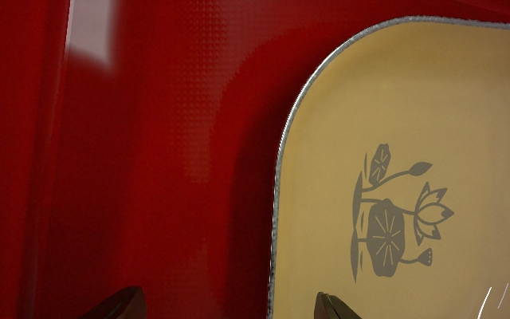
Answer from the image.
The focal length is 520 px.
Question: Say whether the spot at pixel (358, 41) is less than 1.4 in from the pincer tips.
Answer: no

Question: The gripper must shift which way to line up with the spot at pixel (374, 161), left or right?
Answer: right

Question: How far off is the spot at pixel (95, 33) from the hand's fingertips?
Answer: 3.3 in

